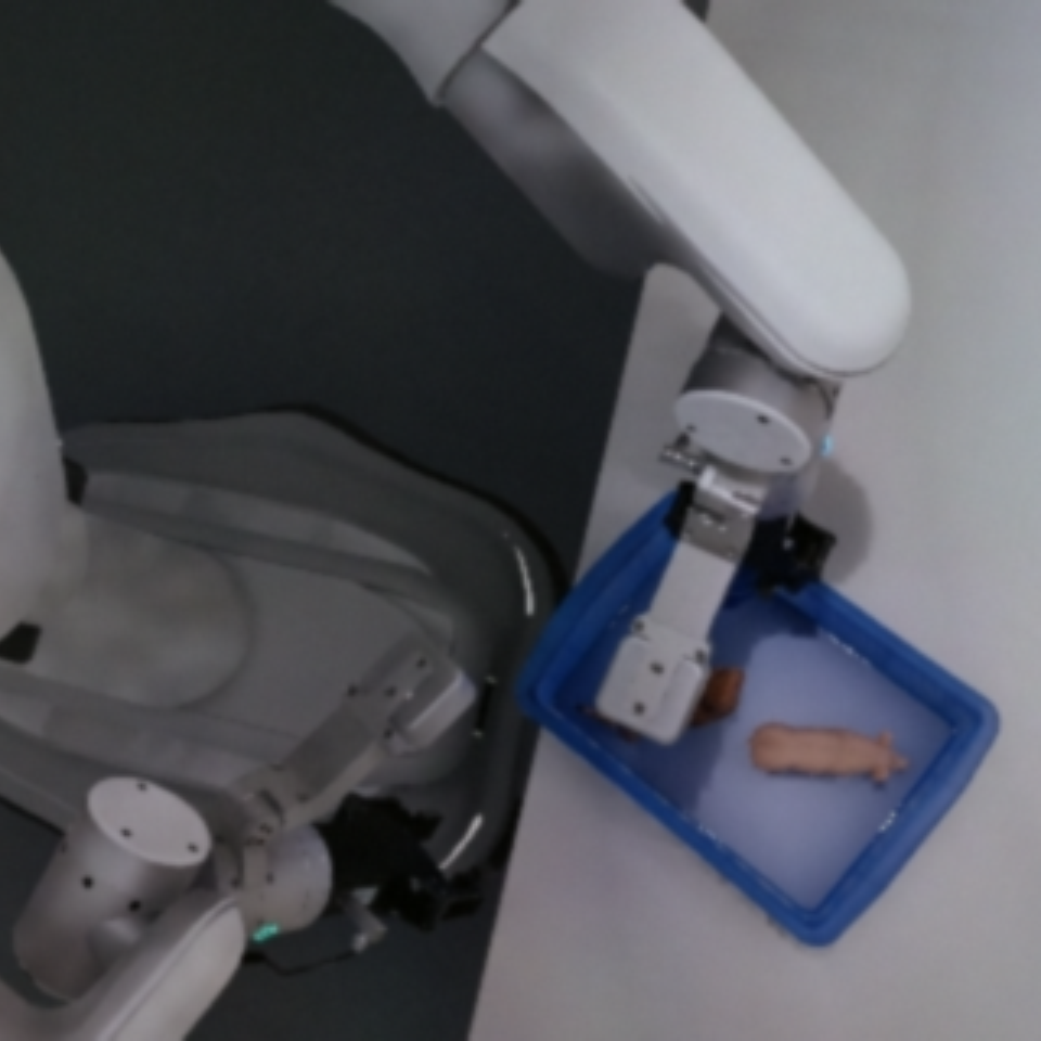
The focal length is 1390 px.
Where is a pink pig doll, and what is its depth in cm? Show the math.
Pixel: (769, 736)
Opposite edges: (748, 744), (907, 758)
Size in the image = √((907 − 748)² + (758 − 744)²) = 160 px
Real size ≈ 9.9 cm
Depth = focal length × real size ÷ size in the image = 1390 × 9.9 ÷ 160 = 86.0 cm
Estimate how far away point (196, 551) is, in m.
1.506
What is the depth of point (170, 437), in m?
1.807
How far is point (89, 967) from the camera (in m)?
0.589
